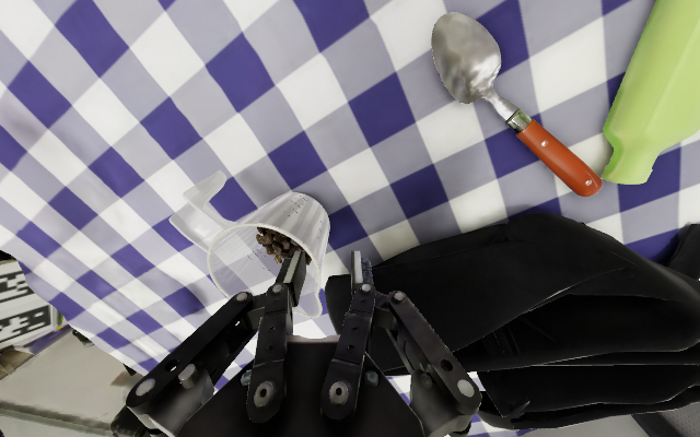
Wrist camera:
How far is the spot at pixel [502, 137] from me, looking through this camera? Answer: ~18.5 cm
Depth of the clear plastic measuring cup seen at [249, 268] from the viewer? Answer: ~19.8 cm
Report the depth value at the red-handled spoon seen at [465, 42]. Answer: ~15.2 cm
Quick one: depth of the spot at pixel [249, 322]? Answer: ~12.4 cm
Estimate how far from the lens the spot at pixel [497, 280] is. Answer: ~16.7 cm
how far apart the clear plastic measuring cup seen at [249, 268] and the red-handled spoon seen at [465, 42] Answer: ~24.0 cm
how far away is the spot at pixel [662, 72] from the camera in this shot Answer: ~14.0 cm
